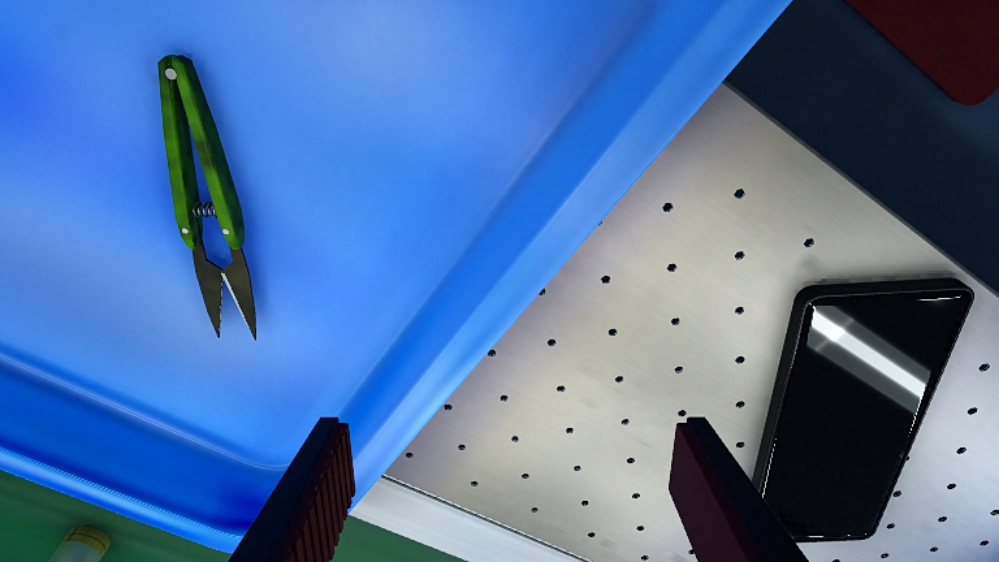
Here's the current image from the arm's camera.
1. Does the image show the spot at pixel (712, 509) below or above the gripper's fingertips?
The spot at pixel (712, 509) appears below the gripper's fingertips in the image.
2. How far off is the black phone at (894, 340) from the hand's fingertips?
191 millimetres, roughly.
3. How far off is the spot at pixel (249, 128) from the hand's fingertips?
145 millimetres, roughly.
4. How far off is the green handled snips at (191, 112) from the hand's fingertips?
152 millimetres, roughly.
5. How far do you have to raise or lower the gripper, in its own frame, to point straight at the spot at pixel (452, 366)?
Go 13 millimetres down.
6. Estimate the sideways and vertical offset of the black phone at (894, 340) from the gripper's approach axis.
You'd move 169 millimetres right and 15 millimetres down.
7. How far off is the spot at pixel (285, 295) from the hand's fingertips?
132 millimetres, roughly.
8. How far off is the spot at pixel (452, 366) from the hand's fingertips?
66 millimetres, roughly.
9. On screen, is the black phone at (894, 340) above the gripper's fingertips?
Yes.
